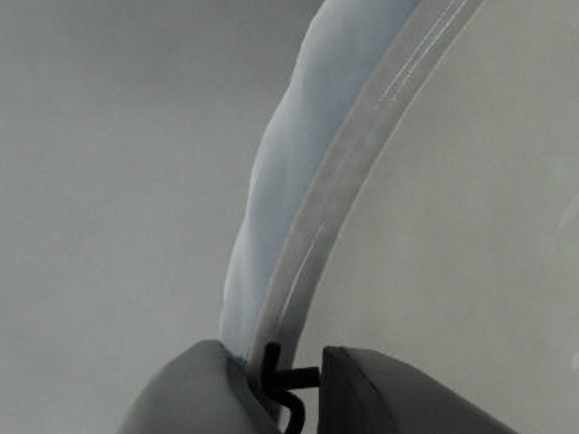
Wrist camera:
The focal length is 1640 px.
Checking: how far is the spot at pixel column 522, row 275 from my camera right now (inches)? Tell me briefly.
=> It's 6 inches away.
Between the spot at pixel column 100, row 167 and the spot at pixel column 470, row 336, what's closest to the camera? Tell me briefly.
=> The nearer one is the spot at pixel column 470, row 336.
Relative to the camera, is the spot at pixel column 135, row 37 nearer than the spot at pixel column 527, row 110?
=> no
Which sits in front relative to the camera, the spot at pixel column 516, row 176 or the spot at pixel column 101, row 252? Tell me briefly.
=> The spot at pixel column 516, row 176 is the nearer one.
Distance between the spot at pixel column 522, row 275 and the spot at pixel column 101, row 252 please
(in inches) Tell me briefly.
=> Close to 5 inches.
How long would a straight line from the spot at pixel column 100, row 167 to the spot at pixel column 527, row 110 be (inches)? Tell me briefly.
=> Roughly 5 inches.
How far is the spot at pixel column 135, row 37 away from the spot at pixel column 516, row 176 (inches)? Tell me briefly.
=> roughly 4 inches
